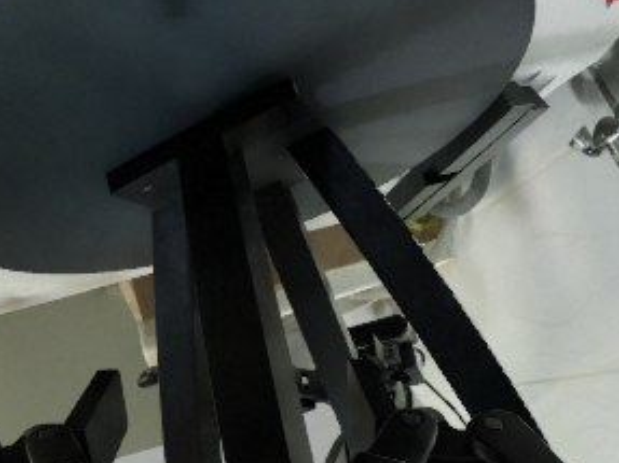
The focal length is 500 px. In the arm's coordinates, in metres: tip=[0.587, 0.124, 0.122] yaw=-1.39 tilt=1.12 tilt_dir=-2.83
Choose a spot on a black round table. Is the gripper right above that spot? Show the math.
Black round table: pixel (37, 100)
Where the gripper would land: (134, 46)
Offset right in the image ~ -0.049 m
Offset up in the image ~ -0.013 m
Image right, in the arm's axes = (cos(yaw), sin(yaw)) = (cos(-1.39), sin(-1.39)) = (0.180, -0.984)
Image up, in the arm's axes = (-sin(yaw), cos(yaw)) = (0.984, 0.180)
Move = offset right * image right + offset up * image up = -0.049 * (0.180, -0.984) + (-0.013) * (0.984, 0.180) = (-0.022, 0.046) m
Goal = tip + move = (0.587, 0.124) + (-0.022, 0.046) = (0.565, 0.170) m
Distance to move = sqrt((-0.022)**2 + 0.046**2) = 0.051 m
Lined up (within 0.02 m)? 0.051 >= 0.02, so no
